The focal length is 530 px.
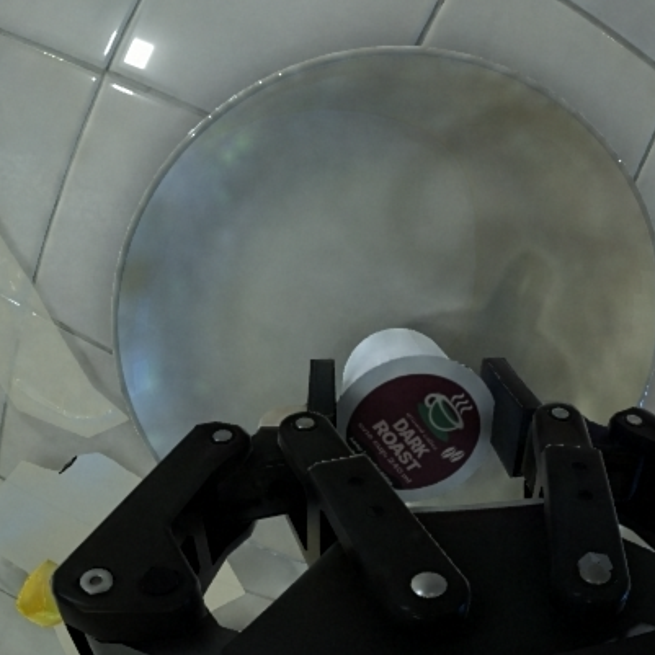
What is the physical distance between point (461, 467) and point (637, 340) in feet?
0.339

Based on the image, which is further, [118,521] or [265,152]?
[265,152]

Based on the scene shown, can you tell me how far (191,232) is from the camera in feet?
0.633

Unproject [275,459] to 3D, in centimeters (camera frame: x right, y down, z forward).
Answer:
(-1.1, 2.9, 11.3)

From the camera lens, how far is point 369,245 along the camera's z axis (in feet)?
0.663

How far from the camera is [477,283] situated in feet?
0.679

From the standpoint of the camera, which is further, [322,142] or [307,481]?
[322,142]

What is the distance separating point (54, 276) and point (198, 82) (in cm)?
10.6

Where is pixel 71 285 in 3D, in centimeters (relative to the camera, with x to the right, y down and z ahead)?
(-11.4, -1.7, 21.6)

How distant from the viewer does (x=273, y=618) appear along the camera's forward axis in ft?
0.224

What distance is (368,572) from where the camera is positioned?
71 millimetres

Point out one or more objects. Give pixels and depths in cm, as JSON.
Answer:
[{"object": "white paper strip", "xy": [38, 383], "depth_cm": 23.1}]

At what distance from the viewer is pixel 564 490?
0.277 ft

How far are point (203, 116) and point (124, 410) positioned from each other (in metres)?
0.138

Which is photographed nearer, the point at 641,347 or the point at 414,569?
the point at 414,569

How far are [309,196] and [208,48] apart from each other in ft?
0.239

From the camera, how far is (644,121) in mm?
189

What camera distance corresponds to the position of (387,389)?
0.477 ft
